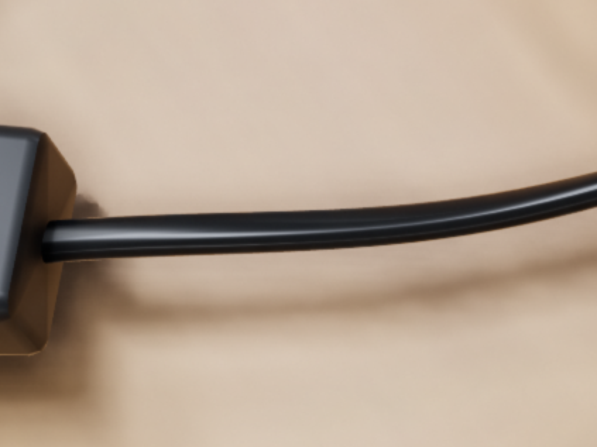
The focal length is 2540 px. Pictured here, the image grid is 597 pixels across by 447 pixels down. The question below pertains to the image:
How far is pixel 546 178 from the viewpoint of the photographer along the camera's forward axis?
1.006ft

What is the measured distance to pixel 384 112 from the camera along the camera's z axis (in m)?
0.313

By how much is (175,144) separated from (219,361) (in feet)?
0.094

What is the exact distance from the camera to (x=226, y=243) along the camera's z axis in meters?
0.296

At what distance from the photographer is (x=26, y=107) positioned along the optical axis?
0.322 meters

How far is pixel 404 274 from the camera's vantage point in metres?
0.307

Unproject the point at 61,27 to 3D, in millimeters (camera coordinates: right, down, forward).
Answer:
(-30, -25, 325)

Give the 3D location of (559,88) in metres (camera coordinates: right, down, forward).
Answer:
(0.032, -0.017, 0.309)

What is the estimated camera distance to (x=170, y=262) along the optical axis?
1.026ft

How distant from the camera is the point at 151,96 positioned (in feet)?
1.048

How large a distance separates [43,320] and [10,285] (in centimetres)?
1.1

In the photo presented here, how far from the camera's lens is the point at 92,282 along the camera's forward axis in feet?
1.030

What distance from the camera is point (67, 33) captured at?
0.324m

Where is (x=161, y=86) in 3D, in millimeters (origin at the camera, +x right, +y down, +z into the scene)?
(-17, -17, 320)
